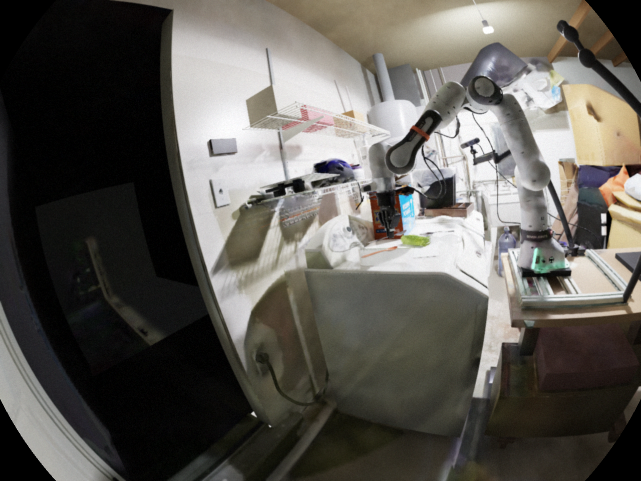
Operator: What depth does the camera see the green brush @ (419,239) at in metres? Number only.
Robot: 0.974
Operator: Range to the point at (200,195) in metres? Number only.
Robot: 0.826
Operator: Distance from the point at (207,422) to the green brush @ (419,239) in metres? Number only.
Robot: 1.481
Operator: How far off is the point at (245,118) from whoever took this picture in metres? Number only.
Robot: 1.002
Operator: What's the camera depth reading for the point at (263,273) in metres? Number only.
Robot: 1.077
Operator: Which is farther from the spot the photo was taken from, the point at (207,422) or the point at (199,197)?
Robot: point at (207,422)
